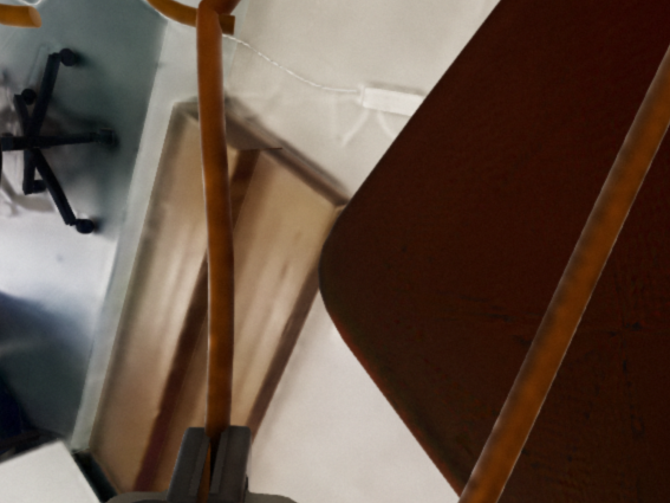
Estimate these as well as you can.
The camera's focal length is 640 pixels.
**Question:** Judging from the image, how far is the surface at (209,429) from the surface at (616,59)?
1) 23 inches
2) 11 inches
**Answer:** 2

**Question:** between the surface at (350,374) and the surface at (495,191) which is further from camera
1) the surface at (350,374)
2) the surface at (495,191)
**Answer:** 1

**Question:** distance from camera to the surface at (616,59)?
1) 13 inches
2) 7 inches
3) 43 inches
4) 24 inches
**Answer:** 1

**Question:** What distance is the surface at (209,429) from the camera at?
1) 9 inches
2) 6 inches
3) 20 inches
4) 13 inches
**Answer:** 2

**Question:** How much deeper does the surface at (390,463) sit in the image than the surface at (221,349)?
1) 43 inches
2) 75 inches
3) 25 inches
**Answer:** 2

**Question:** what is distance of the surface at (418,451) to the camera
1) 77 inches
2) 164 inches
**Answer:** 1

**Question:** Between the surface at (495,191) and the surface at (350,374), how far is it?
1) 105 inches
2) 69 inches
3) 45 inches
4) 161 inches
**Answer:** 2

